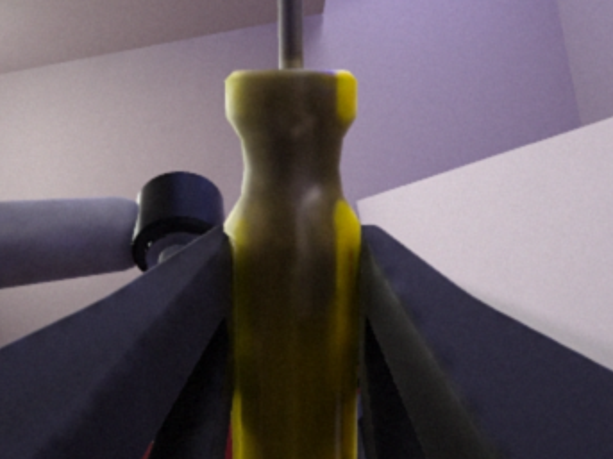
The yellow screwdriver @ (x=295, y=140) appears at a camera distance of 6.9 centimeters.
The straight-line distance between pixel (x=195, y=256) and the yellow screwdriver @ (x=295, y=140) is 1.9 centimeters.
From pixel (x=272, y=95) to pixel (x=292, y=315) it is 2.8 centimeters.
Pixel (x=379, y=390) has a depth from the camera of 7.2 centimeters.
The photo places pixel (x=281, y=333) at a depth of 7.3 centimeters.
